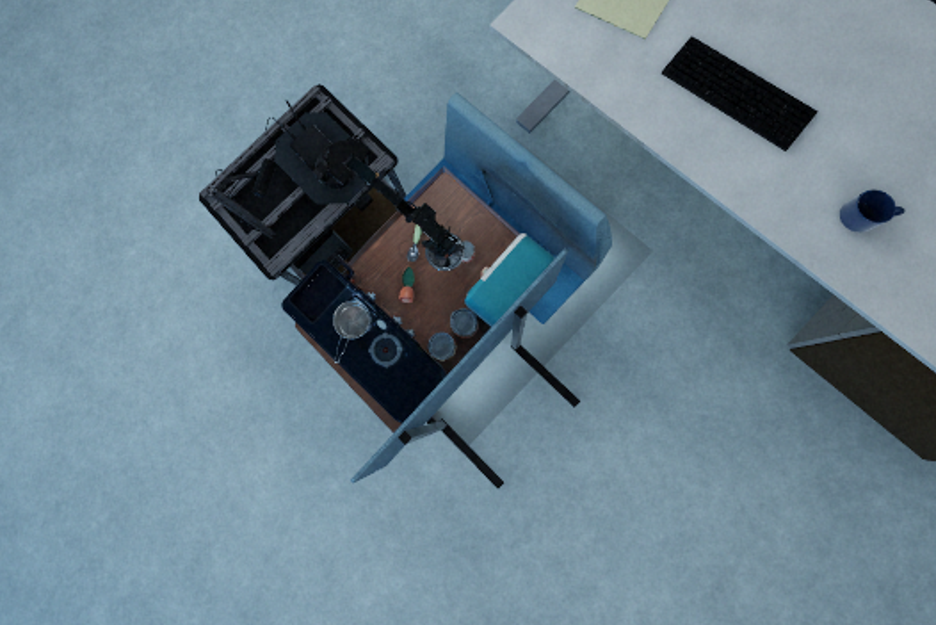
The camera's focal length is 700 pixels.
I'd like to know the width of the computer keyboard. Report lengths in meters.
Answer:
0.13
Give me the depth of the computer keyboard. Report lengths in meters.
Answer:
1.77
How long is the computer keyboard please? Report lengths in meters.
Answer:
0.36
